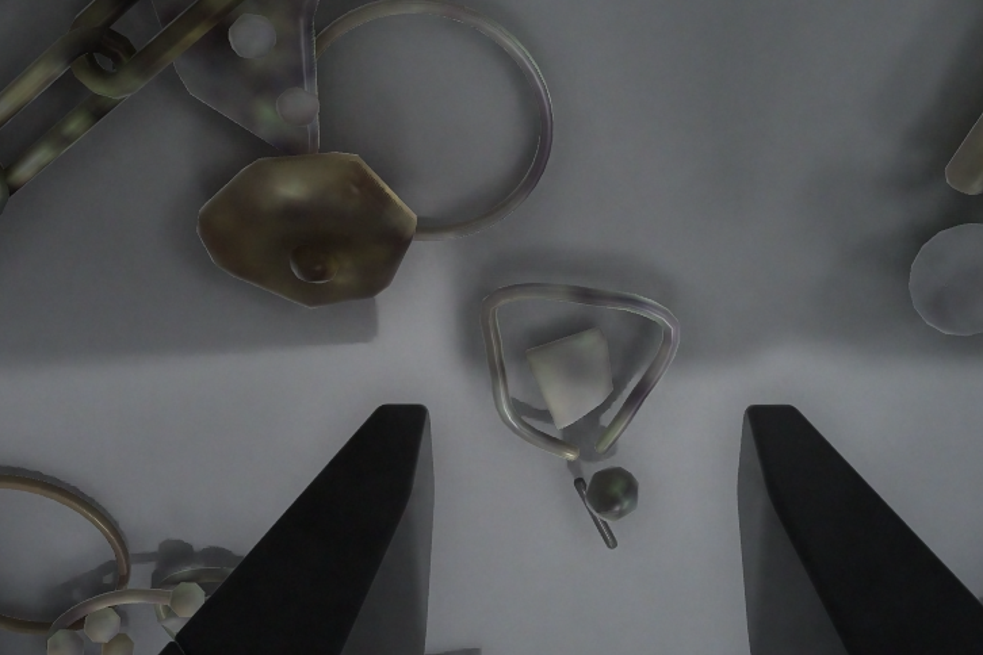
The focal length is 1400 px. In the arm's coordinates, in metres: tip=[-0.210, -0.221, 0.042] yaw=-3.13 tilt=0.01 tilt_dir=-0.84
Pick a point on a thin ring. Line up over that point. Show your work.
Thin ring: at (447, 233)
Spot straight below the gripper: (584, 363)
Error right in the picture ≈ -0.012 m
Error up in the picture ≈ 0.014 m
Picture right, in the arm's axes = (cos(yaw), sin(yaw)) = (cos(-3.13), sin(-3.13)) = (-1.000, -0.012)
Picture up, in the arm's axes = (-sin(yaw), cos(yaw)) = (0.012, -1.000)
Move = error right × picture right + error up × picture up = -0.012 × (-1.000, -0.012) + 0.014 × (0.012, -1.000) = (0.012, -0.014) m
Target = tip + move = (-0.210, -0.221) + (0.012, -0.014) = (-0.198, -0.235) m
Distance to move = √(0.012² + (-0.014)²) = 0.018 m
Lined up before the move (within 0.02 m)? 0.018 < 0.02, so yes
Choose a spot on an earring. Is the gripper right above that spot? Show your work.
Earring: at (504, 399)
Spot straight below the gripper: (584, 363)
Error right in the picture ≈ -0.007 m
Error up in the picture ≈ -0.004 m
Picture right, in the arm's axes = (cos(yaw), sin(yaw)) = (cos(-3.13), sin(-3.13)) = (-1.000, -0.012)
Picture up, in the arm's axes = (-sin(yaw), cos(yaw)) = (0.012, -1.000)
Move = error right × picture right + error up × picture up = -0.007 × (-1.000, -0.012) + (-0.004) × (0.012, -1.000) = (0.007, 0.004) m
Target = tip + move = (-0.210, -0.221) + (0.007, 0.004) = (-0.203, -0.217) m
Distance to move = √(0.007² + 0.004²) = 0.008 m
Lined up (within 0.02 m)? 0.008 < 0.02, so yes
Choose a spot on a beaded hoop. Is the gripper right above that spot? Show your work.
Beaded hoop: at (62, 651)
Spot straight below the gripper: (584, 363)
Error right in the picture ≈ -0.054 m
Error up in the picture ≈ -0.034 m
Picture right, in the arm's axes = (cos(yaw), sin(yaw)) = (cos(-3.13), sin(-3.13)) = (-1.000, -0.012)
Picture up, in the arm's axes = (-sin(yaw), cos(yaw)) = (0.012, -1.000)
Move = error right × picture right + error up × picture up = -0.054 × (-1.000, -0.012) + (-0.034) × (0.012, -1.000) = (0.054, 0.035) m
Target = tip + move = (-0.210, -0.221) + (0.054, 0.035) = (-0.156, -0.186) m
Distance to move = √(0.054² + 0.035²) = 0.064 m
Lined up (within 0.02 m)? 0.064 ≥ 0.02, so no
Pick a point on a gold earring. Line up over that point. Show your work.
Gold earring: at (332, 234)
Spot straight below the gripper: (584, 363)
Error right in the picture ≈ -0.021 m
Error up in the picture ≈ 0.017 m
Picture right, in the arm's axes = (cos(yaw), sin(yaw)) = (cos(-3.13), sin(-3.13)) = (-1.000, -0.012)
Picture up, in the arm's axes = (-sin(yaw), cos(yaw)) = (0.012, -1.000)
Move = error right × picture right + error up × picture up = -0.021 × (-1.000, -0.012) + 0.017 × (0.012, -1.000) = (0.021, -0.017) m
Target = tip + move = (-0.210, -0.221) + (0.021, -0.017) = (-0.189, -0.238) m
Distance to move = √(0.021² + (-0.017)²) = 0.027 m
Lined up before the move (within 0.02 m)? 0.027 ≥ 0.02, so no
